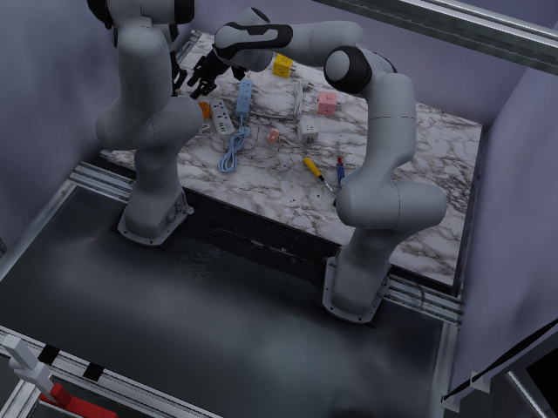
the light blue power strip located at x=241, y=109 depth (from camera):
175cm
distance between the white socket cube located at x=309, y=137 and the light blue power strip located at x=241, y=109:
25cm
the pink socket cube located at x=323, y=109 depth:
180cm
